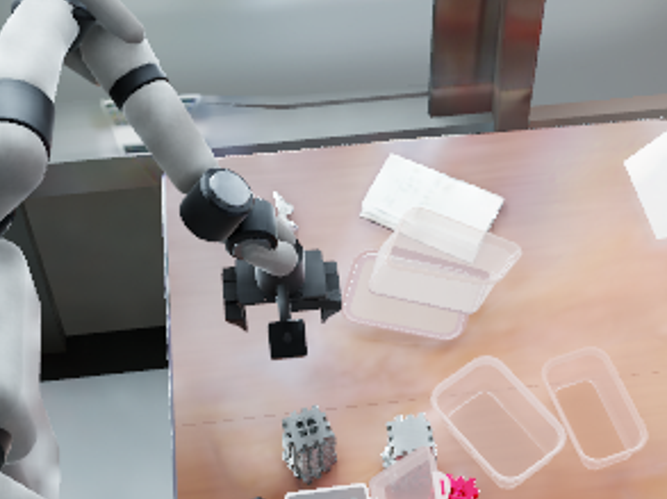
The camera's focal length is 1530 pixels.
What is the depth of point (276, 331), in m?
1.704
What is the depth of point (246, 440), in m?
1.961
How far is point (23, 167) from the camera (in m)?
1.452
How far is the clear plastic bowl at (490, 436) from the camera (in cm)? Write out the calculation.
True size ≈ 17.2 cm
Edge pixels: (455, 372), (541, 468)
Size in the image = √((541 - 455)² + (468 - 372)²) = 129 px
Distance = focal length · true size / size in the image = 1530 · 17.2 / 129 = 204.0 cm
